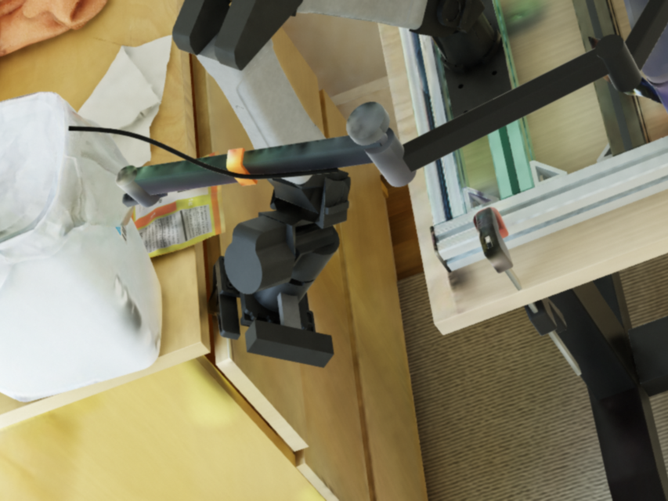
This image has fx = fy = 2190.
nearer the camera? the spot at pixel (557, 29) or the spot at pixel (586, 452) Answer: the spot at pixel (557, 29)
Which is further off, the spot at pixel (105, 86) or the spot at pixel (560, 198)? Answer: the spot at pixel (105, 86)
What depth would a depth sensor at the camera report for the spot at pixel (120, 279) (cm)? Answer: 227cm
